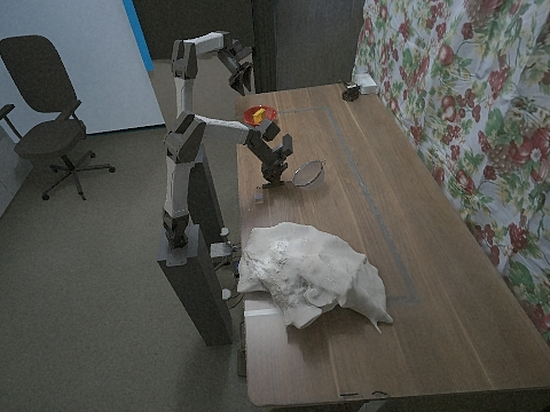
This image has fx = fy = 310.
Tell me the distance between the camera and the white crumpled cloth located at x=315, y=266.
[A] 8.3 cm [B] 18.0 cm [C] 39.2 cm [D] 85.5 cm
D

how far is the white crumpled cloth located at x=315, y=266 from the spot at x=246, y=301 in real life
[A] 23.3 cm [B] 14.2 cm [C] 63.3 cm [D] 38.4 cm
A

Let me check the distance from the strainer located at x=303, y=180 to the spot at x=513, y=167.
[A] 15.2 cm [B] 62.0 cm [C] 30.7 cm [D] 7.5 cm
B

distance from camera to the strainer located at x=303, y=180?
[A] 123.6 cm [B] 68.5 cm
A

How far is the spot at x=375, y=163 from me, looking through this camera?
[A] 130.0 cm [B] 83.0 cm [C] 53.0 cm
A

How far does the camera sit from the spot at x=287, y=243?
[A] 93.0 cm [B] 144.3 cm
A

